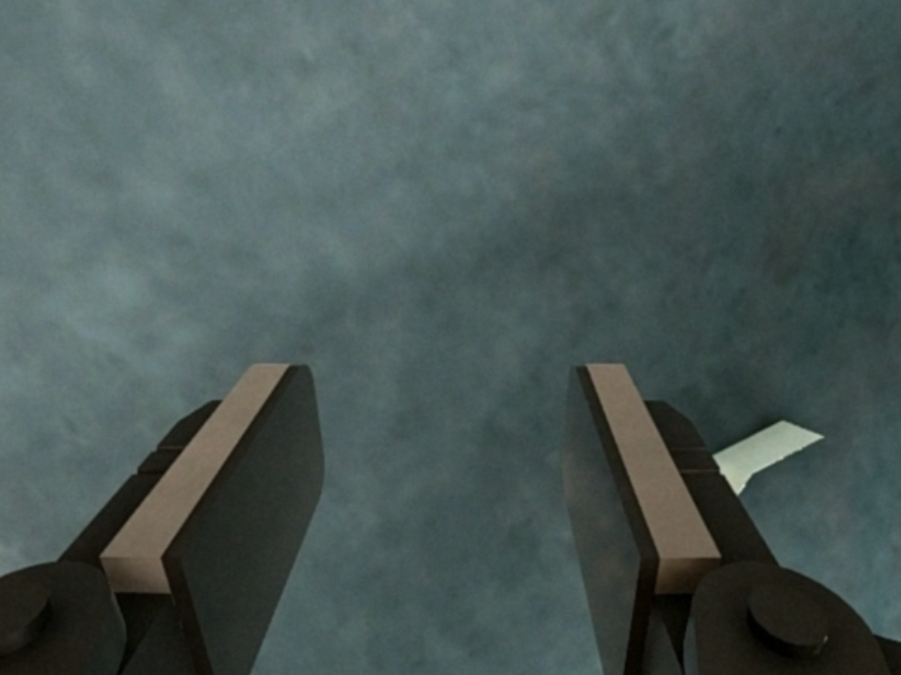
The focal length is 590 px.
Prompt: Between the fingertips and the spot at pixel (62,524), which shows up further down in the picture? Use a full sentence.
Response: The spot at pixel (62,524) is further down in the picture.

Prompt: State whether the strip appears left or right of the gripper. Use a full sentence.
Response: From the hand's current position, the strip is to the right.

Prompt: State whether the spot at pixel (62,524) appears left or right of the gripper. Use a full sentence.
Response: From the hand's current position, the spot at pixel (62,524) is to the left.

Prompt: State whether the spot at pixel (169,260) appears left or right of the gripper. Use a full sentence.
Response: From the hand's current position, the spot at pixel (169,260) is to the left.

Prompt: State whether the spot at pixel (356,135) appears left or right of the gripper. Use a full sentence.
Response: From the hand's current position, the spot at pixel (356,135) is to the left.

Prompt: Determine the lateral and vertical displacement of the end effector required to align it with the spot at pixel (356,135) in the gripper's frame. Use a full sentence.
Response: Aligning the claw with the spot at pixel (356,135) in the tool frame takes 0.028 m left and 0.029 m up.

